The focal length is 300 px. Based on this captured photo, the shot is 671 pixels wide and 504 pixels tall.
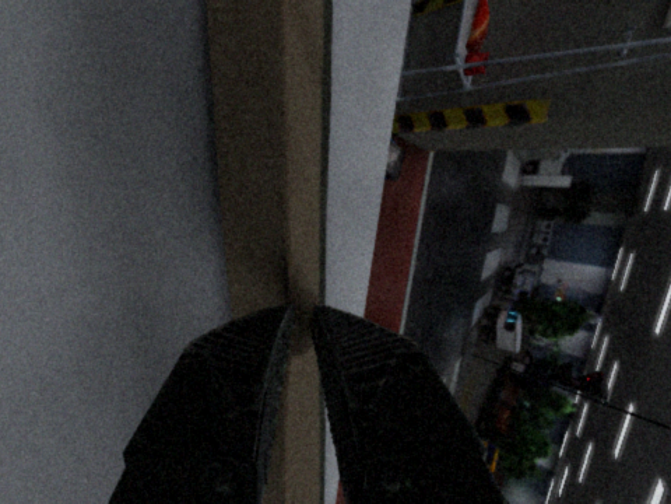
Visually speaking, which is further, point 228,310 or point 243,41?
point 228,310

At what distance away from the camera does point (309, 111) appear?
0.700 ft

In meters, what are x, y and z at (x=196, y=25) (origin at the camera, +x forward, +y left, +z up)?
(0.142, 0.071, 0.112)

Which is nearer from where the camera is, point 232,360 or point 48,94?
point 232,360

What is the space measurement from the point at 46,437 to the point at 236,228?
0.127 m

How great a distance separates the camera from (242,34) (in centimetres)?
11.2

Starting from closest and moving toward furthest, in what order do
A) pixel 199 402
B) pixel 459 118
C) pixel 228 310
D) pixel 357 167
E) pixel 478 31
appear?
1. pixel 199 402
2. pixel 228 310
3. pixel 357 167
4. pixel 478 31
5. pixel 459 118

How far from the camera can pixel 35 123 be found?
99mm

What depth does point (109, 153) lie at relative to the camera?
0.120 m

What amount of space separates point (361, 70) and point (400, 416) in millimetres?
272

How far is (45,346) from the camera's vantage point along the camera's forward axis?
4.45 inches

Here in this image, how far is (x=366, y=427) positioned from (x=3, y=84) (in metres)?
0.157

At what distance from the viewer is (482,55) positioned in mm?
1498

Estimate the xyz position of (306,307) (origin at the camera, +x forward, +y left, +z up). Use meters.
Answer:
(0.124, 0.014, -0.023)

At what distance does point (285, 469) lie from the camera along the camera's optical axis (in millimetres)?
160

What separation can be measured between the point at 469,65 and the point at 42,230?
5.308ft

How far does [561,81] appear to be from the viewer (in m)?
1.509
